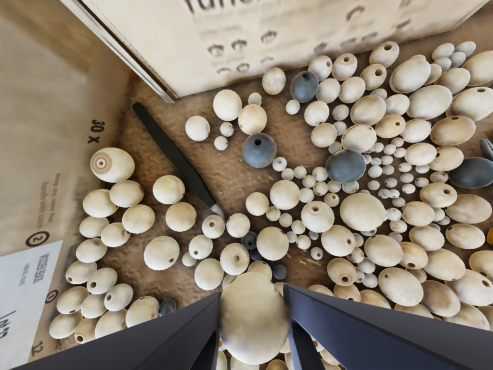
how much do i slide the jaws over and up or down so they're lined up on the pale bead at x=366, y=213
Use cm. Adjust 8.3 centimetres right and 3.6 centimetres up.
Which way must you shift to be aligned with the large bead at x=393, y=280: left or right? Going by the photo, right.
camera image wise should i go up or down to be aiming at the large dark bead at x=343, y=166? Nudge it up.
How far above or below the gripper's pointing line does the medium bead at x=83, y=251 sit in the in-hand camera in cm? 0.3 centimetres up relative to the gripper axis.
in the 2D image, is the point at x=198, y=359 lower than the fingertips Yes.
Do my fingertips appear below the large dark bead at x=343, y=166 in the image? Yes.
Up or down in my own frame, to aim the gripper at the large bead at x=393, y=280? Move the gripper down.
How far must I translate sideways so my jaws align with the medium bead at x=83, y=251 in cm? Around 13.6 centimetres left.
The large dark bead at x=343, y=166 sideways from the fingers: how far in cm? Something like 6.9 centimetres right.
